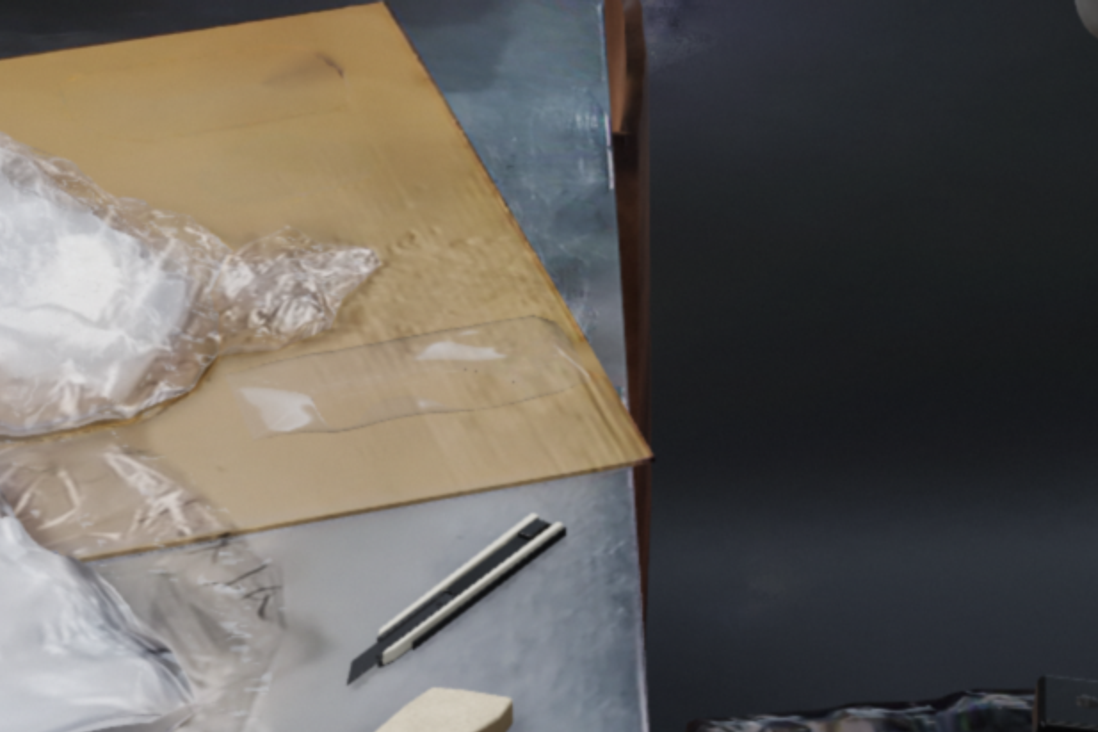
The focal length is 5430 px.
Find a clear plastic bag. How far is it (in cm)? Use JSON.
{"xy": [465, 371], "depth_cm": 272.4}
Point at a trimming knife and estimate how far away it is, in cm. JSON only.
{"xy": [403, 629], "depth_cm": 256.0}
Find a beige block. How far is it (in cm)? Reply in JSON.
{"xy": [454, 718], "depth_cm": 247.7}
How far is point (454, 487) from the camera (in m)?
2.674
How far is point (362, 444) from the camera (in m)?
2.713
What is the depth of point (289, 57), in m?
3.087
